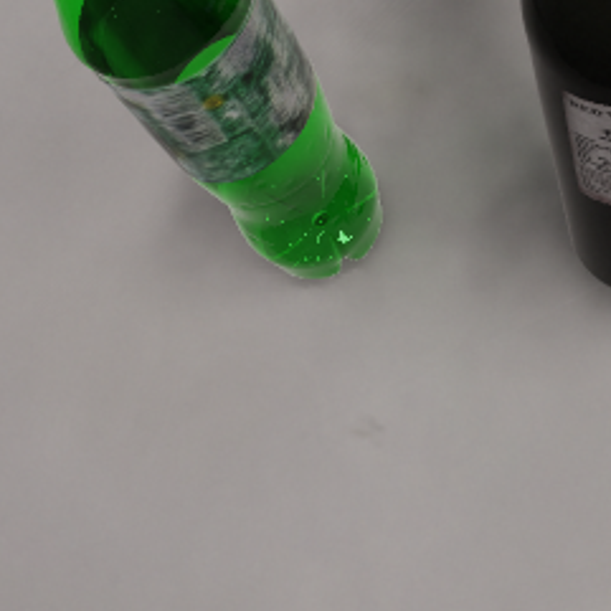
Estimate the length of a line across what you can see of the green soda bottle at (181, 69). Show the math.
Physical size ≈ 6.0 cm
Opposite edges: (123, 103), (283, 13)
Apparent size = √((283 − 123)² + (103 − 13)²) = 184 px
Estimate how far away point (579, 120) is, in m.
0.271
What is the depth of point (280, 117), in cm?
34.7
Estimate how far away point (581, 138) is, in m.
0.280
